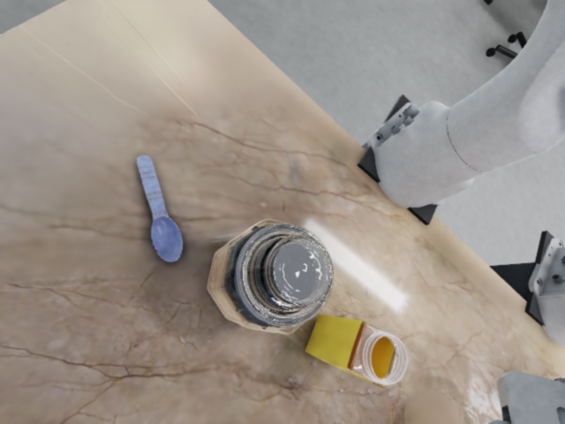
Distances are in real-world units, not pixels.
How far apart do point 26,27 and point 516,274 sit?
97.2 cm

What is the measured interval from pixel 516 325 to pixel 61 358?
0.72m

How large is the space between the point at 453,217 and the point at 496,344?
48.74 inches

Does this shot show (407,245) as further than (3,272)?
Yes

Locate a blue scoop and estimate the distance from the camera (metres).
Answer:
(169, 246), 0.381 metres

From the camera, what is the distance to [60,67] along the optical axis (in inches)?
15.29

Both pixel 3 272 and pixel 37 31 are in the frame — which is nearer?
pixel 3 272

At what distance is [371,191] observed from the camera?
52.3cm

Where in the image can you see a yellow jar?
(372, 344)

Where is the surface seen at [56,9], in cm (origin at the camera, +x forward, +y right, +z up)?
(40.5, -30.3, 27.2)

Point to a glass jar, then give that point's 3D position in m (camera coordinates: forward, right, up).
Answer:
(226,261), at (0.294, -0.055, -0.048)

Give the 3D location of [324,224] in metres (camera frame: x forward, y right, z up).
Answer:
(0.473, 0.066, -0.020)

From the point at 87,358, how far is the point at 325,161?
0.41m

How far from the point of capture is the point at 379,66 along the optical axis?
1.71 m

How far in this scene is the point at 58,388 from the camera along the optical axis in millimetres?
313

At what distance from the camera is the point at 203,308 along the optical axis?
1.250 ft

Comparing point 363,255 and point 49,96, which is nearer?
point 49,96

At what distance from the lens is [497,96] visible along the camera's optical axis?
351 mm

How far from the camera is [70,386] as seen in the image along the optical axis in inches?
12.45

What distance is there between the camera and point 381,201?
526mm
